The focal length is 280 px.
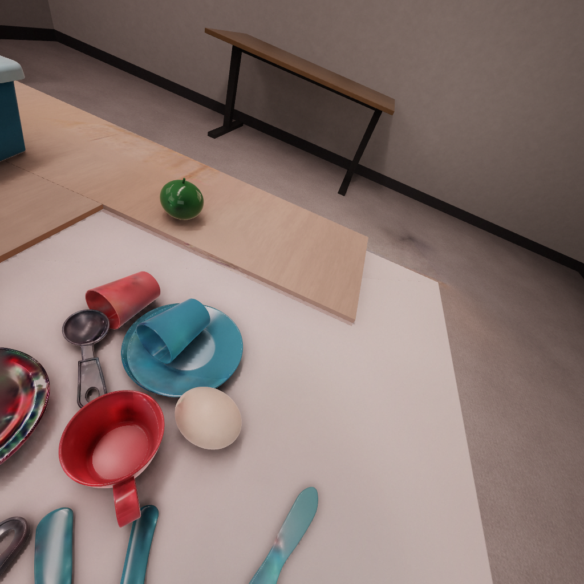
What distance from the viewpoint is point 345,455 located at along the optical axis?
25.6 centimetres

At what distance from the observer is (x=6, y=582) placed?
15.5 cm

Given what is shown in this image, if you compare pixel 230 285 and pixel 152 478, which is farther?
pixel 230 285

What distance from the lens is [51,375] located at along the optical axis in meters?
0.229

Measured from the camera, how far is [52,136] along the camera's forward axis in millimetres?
451

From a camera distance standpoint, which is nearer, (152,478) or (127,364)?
(152,478)

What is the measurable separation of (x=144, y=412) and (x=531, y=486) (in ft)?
5.170

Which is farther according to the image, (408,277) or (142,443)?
(408,277)

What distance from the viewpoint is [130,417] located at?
21.9 centimetres

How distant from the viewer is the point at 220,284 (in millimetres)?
352

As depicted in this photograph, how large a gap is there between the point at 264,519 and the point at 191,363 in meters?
0.139

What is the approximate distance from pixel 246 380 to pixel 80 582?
6.30 inches

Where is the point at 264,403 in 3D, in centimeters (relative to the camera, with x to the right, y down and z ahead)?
(-2.6, 10.7, 26.6)

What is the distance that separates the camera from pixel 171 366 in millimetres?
257

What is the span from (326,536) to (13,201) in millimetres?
479

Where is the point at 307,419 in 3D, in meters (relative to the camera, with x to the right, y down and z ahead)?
(0.015, 0.123, 0.268)

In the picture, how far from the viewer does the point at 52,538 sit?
16.8 centimetres
